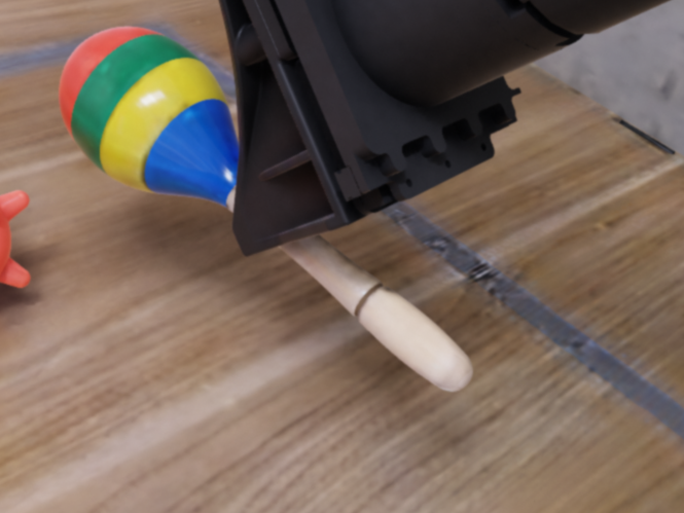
the multicoloured maraca at 147,106 depth value:
37.7 cm
distance camera to the spot at pixel 403,57:
28.7 cm
the spot at pixel 78,325 z distance from camera:
44.7 cm
more remote of the spot at pixel 385,443 and the spot at pixel 355,313:
the spot at pixel 385,443
depth reading for the spot at pixel 350,479:
41.4 cm
